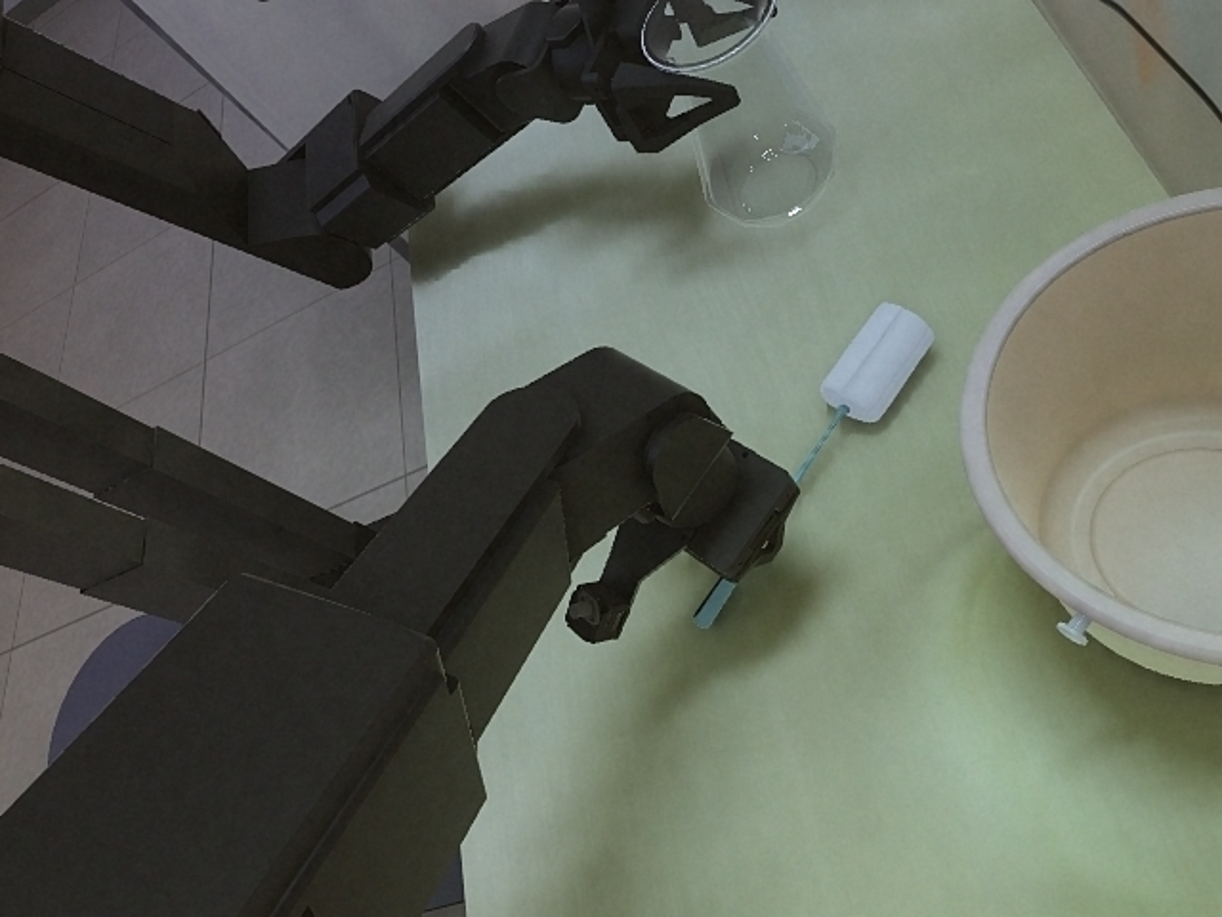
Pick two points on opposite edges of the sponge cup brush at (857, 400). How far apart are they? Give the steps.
Physical span ~ 4.4 cm
Edge pixels: (827, 378), (880, 416)
Span in pixels = sqrt((880 - 827)**2 + (416 - 378)**2) = 65 px
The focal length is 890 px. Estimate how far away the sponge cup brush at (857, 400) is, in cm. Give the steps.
Distance = focal length * physical span / span in pixels = 890 * 4.4 / 65 = 60.2 cm
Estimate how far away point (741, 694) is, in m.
0.590
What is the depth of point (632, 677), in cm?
62.9
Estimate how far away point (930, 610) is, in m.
0.558
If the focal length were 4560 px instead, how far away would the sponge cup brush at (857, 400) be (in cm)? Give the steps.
Distance = focal length * physical span / span in pixels = 4560 * 4.4 / 65 = 308.7 cm
